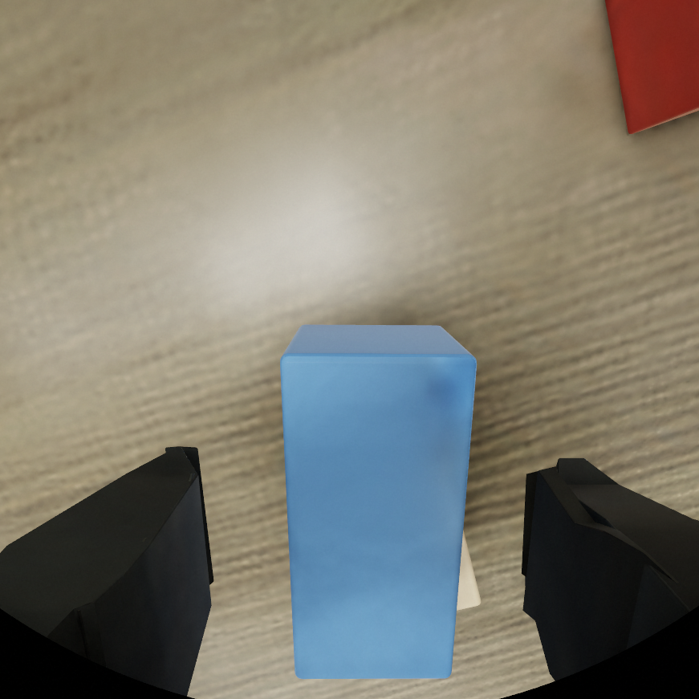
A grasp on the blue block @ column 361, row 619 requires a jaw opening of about 0.028 meters.
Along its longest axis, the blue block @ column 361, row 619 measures 0.062 meters.
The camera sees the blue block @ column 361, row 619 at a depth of 0.083 meters.
